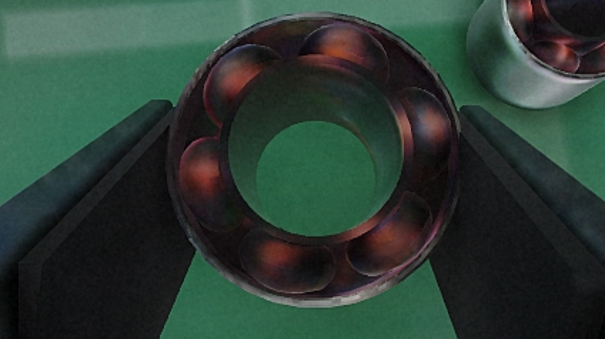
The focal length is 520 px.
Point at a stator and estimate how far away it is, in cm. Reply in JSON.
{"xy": [421, 157], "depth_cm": 7.8}
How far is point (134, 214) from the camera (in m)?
0.065
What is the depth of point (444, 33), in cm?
18.4
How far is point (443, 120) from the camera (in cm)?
7.7
